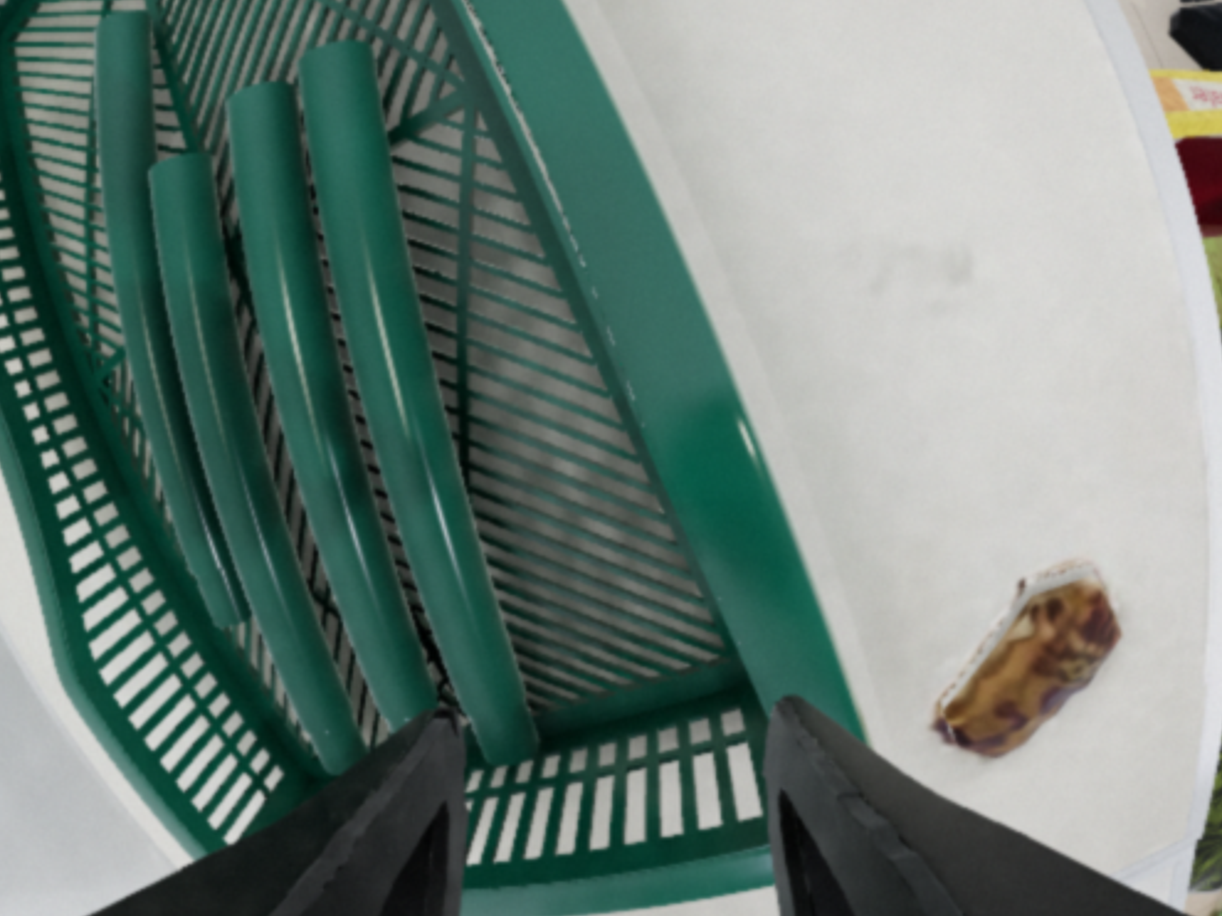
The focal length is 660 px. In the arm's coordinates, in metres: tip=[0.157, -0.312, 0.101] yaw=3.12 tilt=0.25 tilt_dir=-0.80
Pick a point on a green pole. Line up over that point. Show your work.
Green pole: at (275, 166)
Spot straight below the gripper: (673, 541)
Gap right in the image ≈ -0.094 m
Gap up in the image ≈ 0.106 m
Image right, in the arm's axes = (cos(yaw), sin(yaw)) = (cos(3.12), sin(3.12)) = (-1.000, 0.022)
Image up, in the arm's axes = (-sin(yaw), cos(yaw)) = (-0.022, -1.000)
Move = gap right · image right + gap up · image up = -0.094 · (-1.000, 0.022) + 0.106 · (-0.022, -1.000) = (0.092, -0.108) m
Target = tip + move = (0.157, -0.312) + (0.092, -0.108) = (0.249, -0.420) m
Length of the move = √(0.092² + (-0.108)²) = 0.142 m
Lined up before the move (within 0.02 m)? 0.142 ≥ 0.02, so no
